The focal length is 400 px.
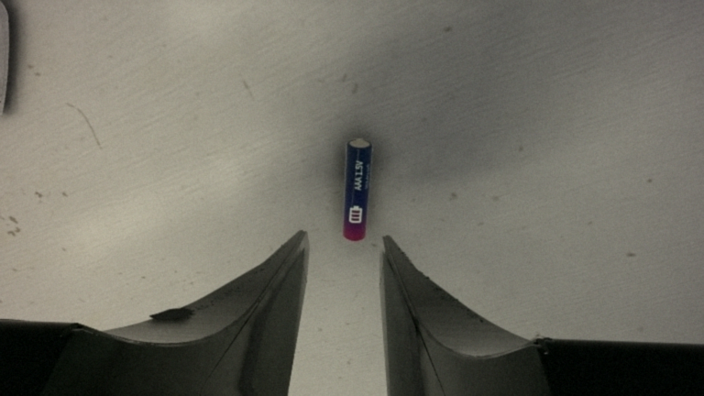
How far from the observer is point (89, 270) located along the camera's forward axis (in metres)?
0.196

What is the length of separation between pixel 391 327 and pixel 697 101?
141 millimetres

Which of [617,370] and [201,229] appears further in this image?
[201,229]

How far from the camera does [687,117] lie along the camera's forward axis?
14.8 centimetres

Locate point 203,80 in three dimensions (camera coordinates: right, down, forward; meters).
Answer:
(-0.055, -0.043, 0.146)

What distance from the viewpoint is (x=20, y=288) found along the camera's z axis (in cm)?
20.4

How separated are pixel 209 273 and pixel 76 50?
10.8 centimetres

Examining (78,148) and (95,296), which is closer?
(78,148)

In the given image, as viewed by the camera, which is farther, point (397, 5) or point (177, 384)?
point (397, 5)

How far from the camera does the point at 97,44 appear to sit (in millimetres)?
141

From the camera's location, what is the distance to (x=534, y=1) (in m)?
0.130

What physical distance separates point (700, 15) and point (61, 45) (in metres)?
0.218

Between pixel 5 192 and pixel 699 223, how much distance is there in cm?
30.2

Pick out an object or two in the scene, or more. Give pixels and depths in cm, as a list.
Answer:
- navy pink battery (354, 191): 15.7 cm

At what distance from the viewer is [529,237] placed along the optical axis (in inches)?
7.03

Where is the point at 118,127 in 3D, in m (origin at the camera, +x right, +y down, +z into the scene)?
(-0.092, -0.028, 0.157)

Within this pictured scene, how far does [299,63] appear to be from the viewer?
14.2cm

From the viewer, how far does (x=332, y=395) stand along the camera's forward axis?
0.800 ft
